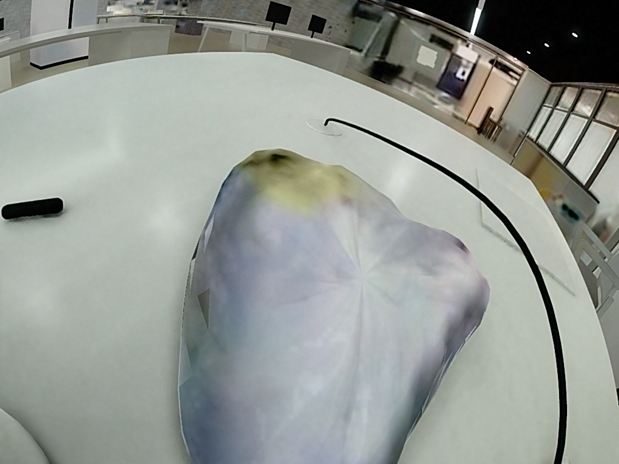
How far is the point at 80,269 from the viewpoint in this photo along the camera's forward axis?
0.132m

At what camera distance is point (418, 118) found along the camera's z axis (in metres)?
0.752

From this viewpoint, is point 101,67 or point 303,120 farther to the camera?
point 101,67

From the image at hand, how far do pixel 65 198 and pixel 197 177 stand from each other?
120mm

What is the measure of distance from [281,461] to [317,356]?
46 mm

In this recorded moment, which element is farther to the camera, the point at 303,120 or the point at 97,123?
the point at 303,120

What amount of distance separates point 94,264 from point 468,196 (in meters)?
0.467

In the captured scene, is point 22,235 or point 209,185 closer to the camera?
point 22,235

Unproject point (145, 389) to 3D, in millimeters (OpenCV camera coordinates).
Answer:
(-77, 74, 102)

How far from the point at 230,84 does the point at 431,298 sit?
20.62 inches

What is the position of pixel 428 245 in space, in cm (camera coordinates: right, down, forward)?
(7.9, 0.9, 17.4)

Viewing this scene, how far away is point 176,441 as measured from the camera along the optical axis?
89 millimetres

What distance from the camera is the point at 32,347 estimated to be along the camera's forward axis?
0.087 metres

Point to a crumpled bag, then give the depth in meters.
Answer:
(356,292), 0.131 meters

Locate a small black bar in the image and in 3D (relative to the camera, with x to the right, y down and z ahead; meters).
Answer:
(17, 211), at (-0.219, -0.015, 0.128)

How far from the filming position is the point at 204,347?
0.339ft

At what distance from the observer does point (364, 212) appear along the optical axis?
0.180 m

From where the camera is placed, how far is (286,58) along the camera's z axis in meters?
0.989

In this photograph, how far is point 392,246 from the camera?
161 millimetres
